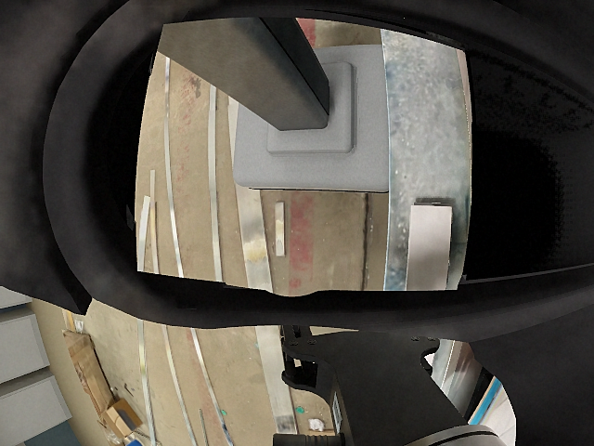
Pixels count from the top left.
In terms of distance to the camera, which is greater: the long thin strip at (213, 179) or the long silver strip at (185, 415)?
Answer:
The long silver strip, by depth.
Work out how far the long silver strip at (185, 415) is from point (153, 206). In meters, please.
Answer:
Best guess: 1.47 metres.
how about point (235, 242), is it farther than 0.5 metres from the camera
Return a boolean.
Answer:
True
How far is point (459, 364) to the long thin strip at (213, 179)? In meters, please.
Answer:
That's roughly 1.24 metres.
